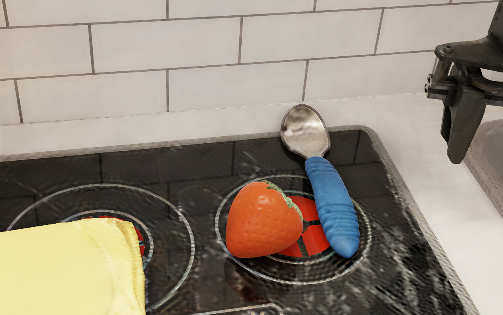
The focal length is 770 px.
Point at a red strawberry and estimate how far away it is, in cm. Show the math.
Position in the image: (278, 228)
Opposite edges: (227, 218), (302, 218)
Apparent span = 302 - 227 = 75 px
True span ≈ 4.1 cm
Depth = focal length · true span / apparent span = 770 · 4.1 / 75 = 42.1 cm
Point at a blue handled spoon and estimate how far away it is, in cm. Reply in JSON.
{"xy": [304, 134], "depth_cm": 51.8}
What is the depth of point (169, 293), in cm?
40.6
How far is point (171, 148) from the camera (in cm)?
50.0
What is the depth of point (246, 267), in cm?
42.4
